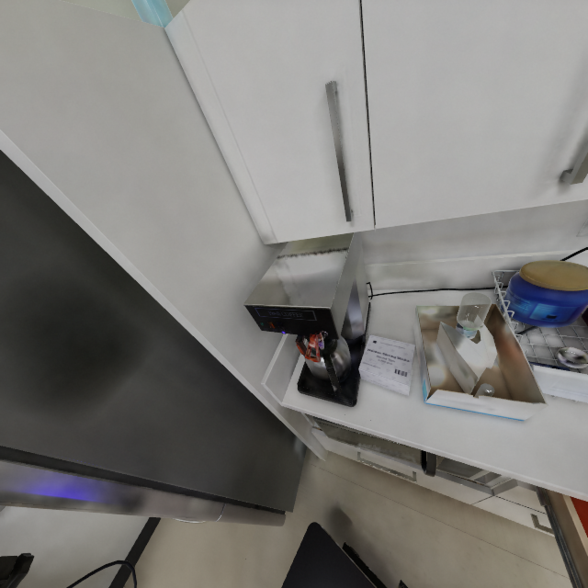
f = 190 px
<question>the cabinet door at x=279, y=113 vs the clear bottle at x=470, y=310, which is further away
Tell me briefly.</question>
<answer>The more distant is the clear bottle.</answer>
<question>Of the cardboard box at x=487, y=360 and the spot at x=57, y=49, which one is farther from the camera? Tell me briefly.</question>
<answer>My answer is the cardboard box at x=487, y=360.</answer>
<question>Which is at a greater distance from the camera, the spot at x=172, y=38 or the white printed package at x=397, y=368? Tell me briefly.</question>
<answer>My answer is the white printed package at x=397, y=368.</answer>
<question>Estimate how far from the lens the blue canister at x=532, y=307 is. (in cm) Tell me briefly.</question>
<answer>Approximately 59.1 cm.</answer>
<question>Say how much deeper the spot at x=357, y=470 sits than the spot at x=459, y=331. (in cm) Tell me briefly.</question>
<answer>About 56.3 cm.</answer>
<question>How far is the spot at x=492, y=528 from where the picture was taken in cm? Tell me briefly.</question>
<answer>Close to 86.4 cm.</answer>
<question>Can you tell how far the spot at x=447, y=430 is from the camera in cm? Tell me briefly.</question>
<answer>Approximately 51.6 cm.</answer>
<question>Camera distance of the spot at x=377, y=262 in cm? Tell me briefly.</question>
<answer>The camera is 89.5 cm from the spot at x=377, y=262.</answer>
